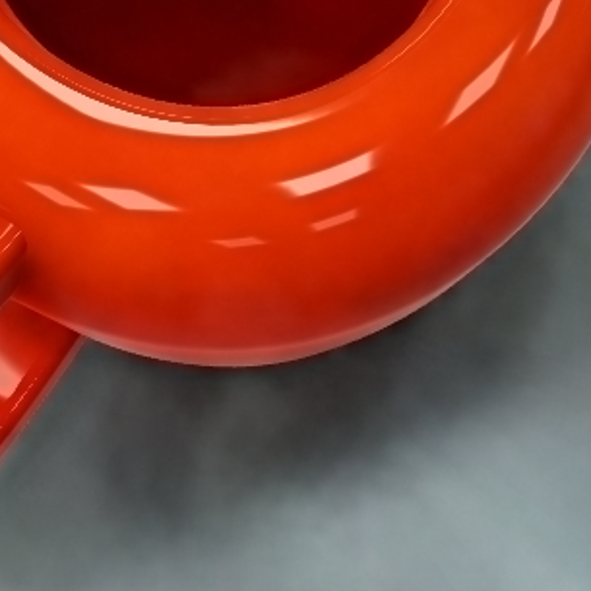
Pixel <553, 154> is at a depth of 9.1 centimeters.
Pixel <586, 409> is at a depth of 16.7 centimeters.
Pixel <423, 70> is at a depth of 8.2 centimeters.
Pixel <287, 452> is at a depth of 16.5 centimeters.
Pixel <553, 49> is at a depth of 8.5 centimeters.
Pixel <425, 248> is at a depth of 8.9 centimeters.
